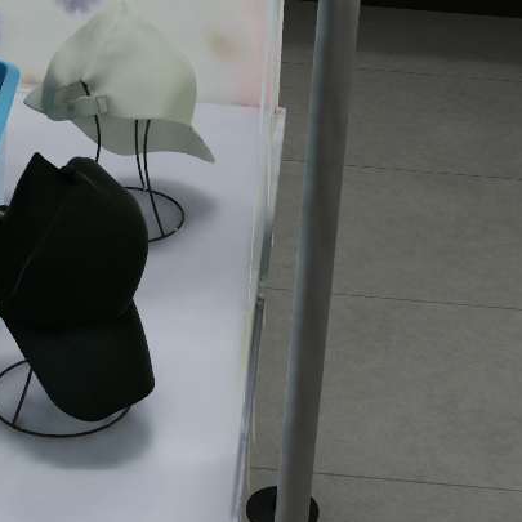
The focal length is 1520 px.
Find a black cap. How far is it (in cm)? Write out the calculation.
Position in the image: (80, 249)
Opposite edges: (19, 178), (150, 392)
Size in pixels = √((150 - 19)² + (392 - 178)²) = 251 px
Actual size ≈ 22.5 cm
Depth = focal length × actual size / size in pixels = 1520 × 22.5 / 251 = 136.3 cm
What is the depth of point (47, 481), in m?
1.352
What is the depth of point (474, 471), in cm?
262.4
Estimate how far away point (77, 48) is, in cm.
163.5
